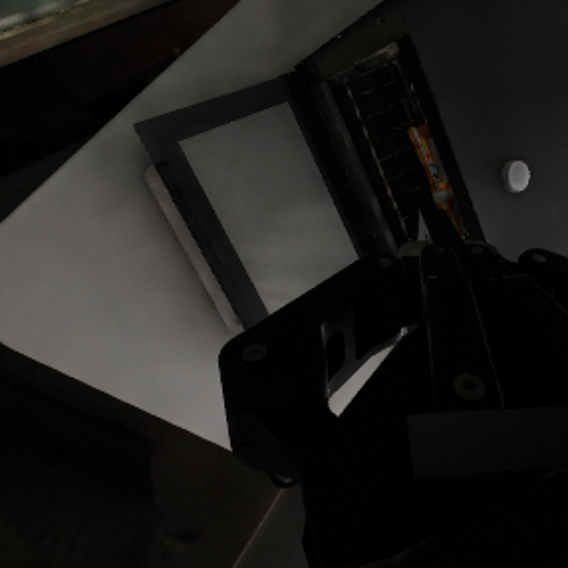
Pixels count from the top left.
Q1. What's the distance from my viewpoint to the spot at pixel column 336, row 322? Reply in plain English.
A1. Close to 0.103 m.

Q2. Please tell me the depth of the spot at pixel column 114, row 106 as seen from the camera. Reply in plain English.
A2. It's roughly 0.943 m from the lens.

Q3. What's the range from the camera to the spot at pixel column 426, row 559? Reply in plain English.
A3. Roughly 0.044 m.

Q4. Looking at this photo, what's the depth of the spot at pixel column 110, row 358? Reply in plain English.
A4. About 0.454 m from the camera.

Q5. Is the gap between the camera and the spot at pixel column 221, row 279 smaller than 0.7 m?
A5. Yes.

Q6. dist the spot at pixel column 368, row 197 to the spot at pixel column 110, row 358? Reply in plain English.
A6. About 0.299 m, straight-line.

